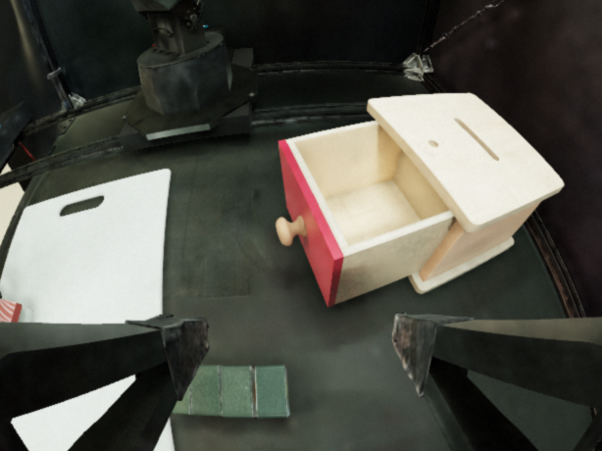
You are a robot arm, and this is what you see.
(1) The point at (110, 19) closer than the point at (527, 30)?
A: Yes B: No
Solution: B
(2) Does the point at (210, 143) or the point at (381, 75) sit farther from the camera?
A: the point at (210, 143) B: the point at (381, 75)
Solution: B
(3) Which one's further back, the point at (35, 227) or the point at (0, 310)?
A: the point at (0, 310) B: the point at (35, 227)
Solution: B
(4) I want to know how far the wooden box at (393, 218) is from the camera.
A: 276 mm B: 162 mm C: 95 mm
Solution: A
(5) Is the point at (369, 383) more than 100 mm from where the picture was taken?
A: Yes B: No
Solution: A
